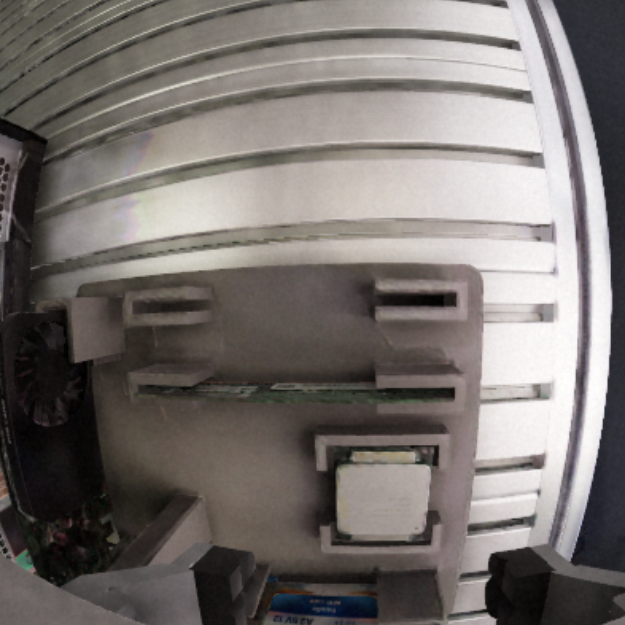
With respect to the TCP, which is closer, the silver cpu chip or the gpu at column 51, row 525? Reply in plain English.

The silver cpu chip — that one's closer.

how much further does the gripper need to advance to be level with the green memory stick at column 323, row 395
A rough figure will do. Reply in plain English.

Looks like 6 centimeters.

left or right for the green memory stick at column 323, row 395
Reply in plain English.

The green memory stick at column 323, row 395? left.

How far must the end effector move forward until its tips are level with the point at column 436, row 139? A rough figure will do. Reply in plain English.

That'd be 6 centimeters.

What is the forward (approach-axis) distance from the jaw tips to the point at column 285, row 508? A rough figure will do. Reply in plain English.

Something like 10 centimeters.

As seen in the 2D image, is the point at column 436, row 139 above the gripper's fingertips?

Yes.

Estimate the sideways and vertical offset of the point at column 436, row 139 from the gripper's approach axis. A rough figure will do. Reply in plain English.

It's 3 centimeters right and 17 centimeters up in the gripper's frame.

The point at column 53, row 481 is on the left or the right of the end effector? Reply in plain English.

For the point at column 53, row 481, it's left.

